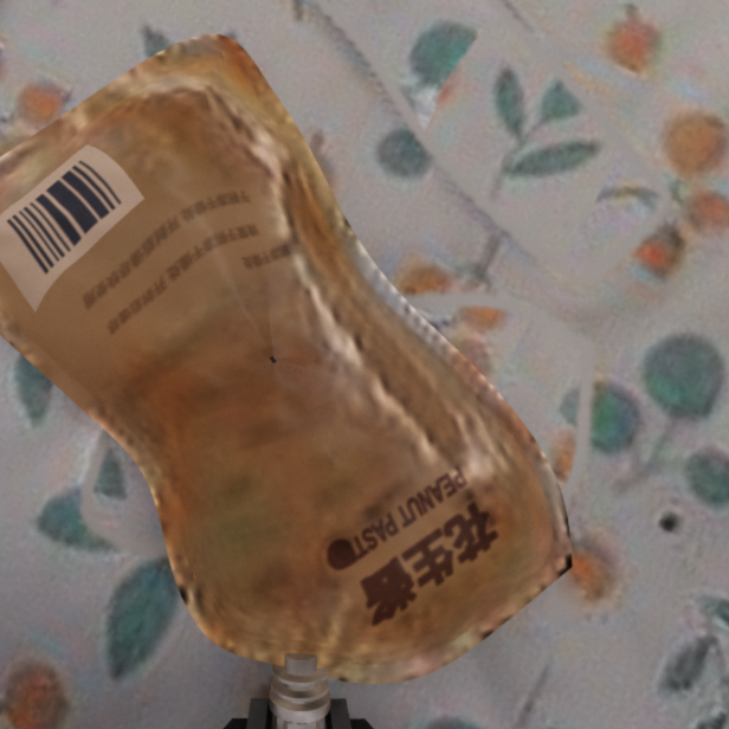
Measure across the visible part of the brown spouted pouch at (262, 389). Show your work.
Real size ≈ 18.5 cm
Opposite edges: (81, 102), (439, 668)
Apparent size = √((439 - 81)² + (668 - 102)²) = 670 px
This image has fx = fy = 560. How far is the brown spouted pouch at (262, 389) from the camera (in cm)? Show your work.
Depth = focal length · real size / apparent size = 560 · 18.5 / 670 = 15.5 cm
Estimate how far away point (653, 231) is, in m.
0.23
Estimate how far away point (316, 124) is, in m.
0.24
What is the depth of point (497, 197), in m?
0.23
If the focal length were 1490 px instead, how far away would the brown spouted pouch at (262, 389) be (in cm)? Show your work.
Depth = focal length · real size / apparent size = 1490 · 18.5 / 670 = 41.1 cm
